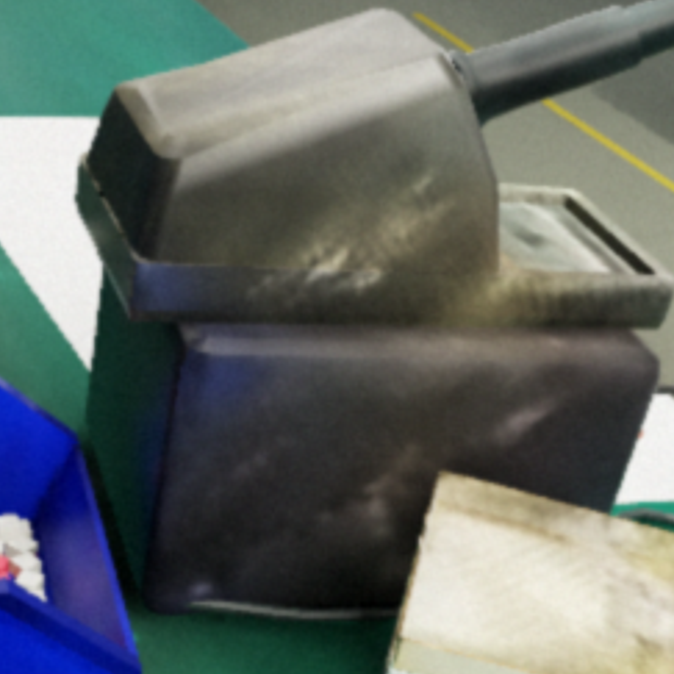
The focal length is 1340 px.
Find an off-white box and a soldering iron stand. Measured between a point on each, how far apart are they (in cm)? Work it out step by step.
Off-white box: pixel (583, 586), depth ≈ 36.6 cm
Soldering iron stand: pixel (289, 181), depth ≈ 34.8 cm
Difference in the image plane ≈ 13.2 cm
Depth difference = 36.6 - 34.8 = 1.8 cm
Total distance = √(difference in the image plane² + depth difference²) = √(13.2² + 1.8²) = 13.3 cm
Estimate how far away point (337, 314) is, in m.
0.371
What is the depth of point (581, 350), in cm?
40.1
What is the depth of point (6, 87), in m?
0.721
